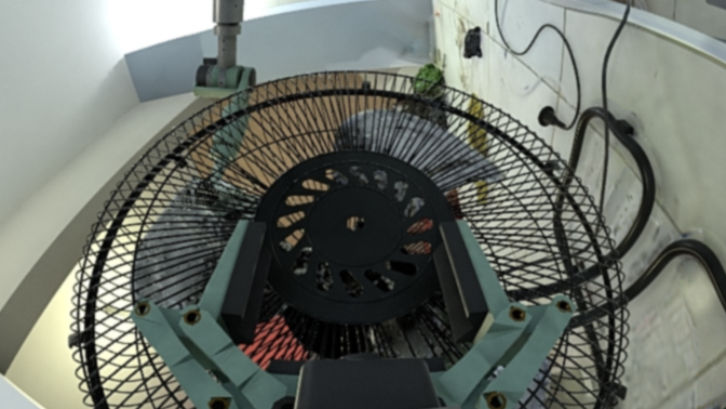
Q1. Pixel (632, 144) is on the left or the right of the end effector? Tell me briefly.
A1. Easy: right.

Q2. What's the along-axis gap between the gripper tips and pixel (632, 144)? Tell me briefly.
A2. 9.2 centimeters ahead.

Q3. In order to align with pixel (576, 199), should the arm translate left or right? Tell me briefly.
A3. Pixel (576, 199)? right.

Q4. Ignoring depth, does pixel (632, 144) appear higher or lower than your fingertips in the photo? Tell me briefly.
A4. In the photo, pixel (632, 144) appears higher than the fingertips.

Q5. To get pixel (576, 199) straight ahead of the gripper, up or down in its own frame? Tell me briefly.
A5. You'd move down.

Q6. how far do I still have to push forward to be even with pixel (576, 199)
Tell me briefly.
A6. Around 18.7 centimeters to go.

